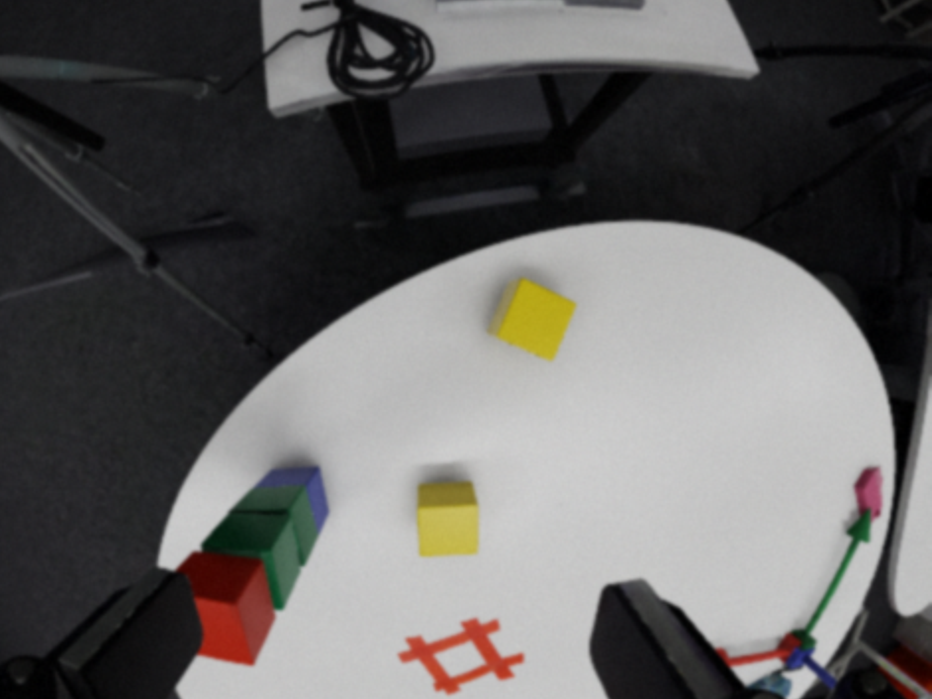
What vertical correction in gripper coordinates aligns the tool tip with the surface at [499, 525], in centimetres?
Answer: 14.0 centimetres down
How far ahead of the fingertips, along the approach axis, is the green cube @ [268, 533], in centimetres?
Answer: 15.5 centimetres
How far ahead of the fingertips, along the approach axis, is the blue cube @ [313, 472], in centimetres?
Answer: 26.6 centimetres
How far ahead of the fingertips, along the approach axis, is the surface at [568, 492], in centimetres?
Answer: 28.9 centimetres
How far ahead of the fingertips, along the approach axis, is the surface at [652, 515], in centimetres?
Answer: 29.0 centimetres
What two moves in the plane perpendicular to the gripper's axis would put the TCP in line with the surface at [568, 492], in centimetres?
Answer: 14.4 centimetres right / 10.9 centimetres down
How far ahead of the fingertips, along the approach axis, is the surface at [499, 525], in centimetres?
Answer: 28.8 centimetres
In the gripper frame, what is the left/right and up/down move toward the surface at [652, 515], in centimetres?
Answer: 24.3 centimetres right / 14.8 centimetres down
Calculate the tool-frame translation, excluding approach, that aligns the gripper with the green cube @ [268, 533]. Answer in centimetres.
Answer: 9.3 centimetres left / 7.8 centimetres down
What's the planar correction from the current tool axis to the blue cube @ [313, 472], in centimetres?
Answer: 9.0 centimetres left / 7.7 centimetres down
